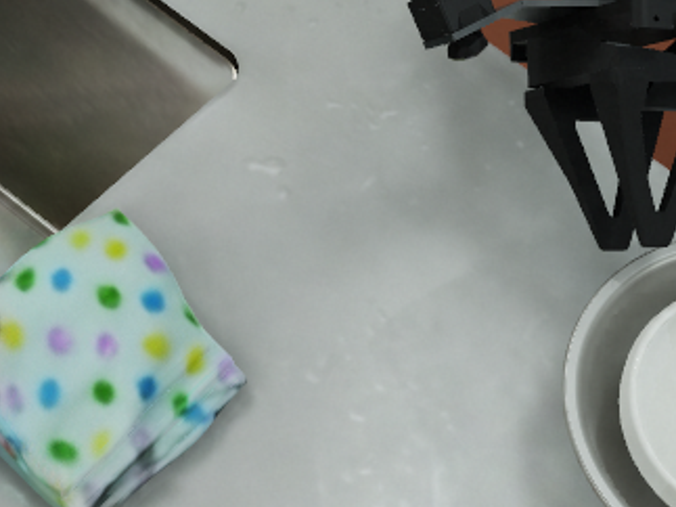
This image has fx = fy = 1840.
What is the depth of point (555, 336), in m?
0.86
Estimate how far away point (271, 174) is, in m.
0.88
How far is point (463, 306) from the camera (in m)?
0.86
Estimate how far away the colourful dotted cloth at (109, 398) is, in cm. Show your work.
Actual span ≈ 10.8 cm
Opposite edges: (0, 277), (169, 464)
Apparent span = sqrt((169 - 0)^2 + (464 - 277)^2) = 252 px
Distance = focal length * actual span / apparent span = 1840 * 10.8 / 252 = 78.9 cm
